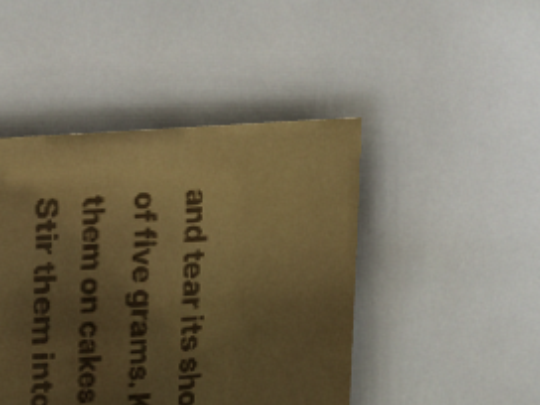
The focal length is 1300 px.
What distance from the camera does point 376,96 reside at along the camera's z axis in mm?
114

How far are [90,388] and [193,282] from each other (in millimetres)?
11

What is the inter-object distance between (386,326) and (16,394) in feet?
0.12

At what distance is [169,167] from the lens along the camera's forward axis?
9.9 cm

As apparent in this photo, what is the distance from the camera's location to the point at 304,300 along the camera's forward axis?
102 mm

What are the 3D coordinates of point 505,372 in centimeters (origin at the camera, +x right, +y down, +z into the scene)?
(2.1, 1.5, 12.1)

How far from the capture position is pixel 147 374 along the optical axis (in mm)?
101

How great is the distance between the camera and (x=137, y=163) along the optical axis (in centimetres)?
9.9

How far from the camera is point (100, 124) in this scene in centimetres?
11.4

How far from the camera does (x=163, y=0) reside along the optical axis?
0.11 m

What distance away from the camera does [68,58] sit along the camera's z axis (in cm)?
11.2

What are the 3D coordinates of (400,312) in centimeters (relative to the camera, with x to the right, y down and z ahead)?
(1.2, 1.0, 11.9)

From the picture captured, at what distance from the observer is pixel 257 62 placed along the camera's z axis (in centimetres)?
11.3

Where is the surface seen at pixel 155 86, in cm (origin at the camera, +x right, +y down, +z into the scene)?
(-1.0, -1.0, 11.3)

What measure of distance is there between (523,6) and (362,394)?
0.04m
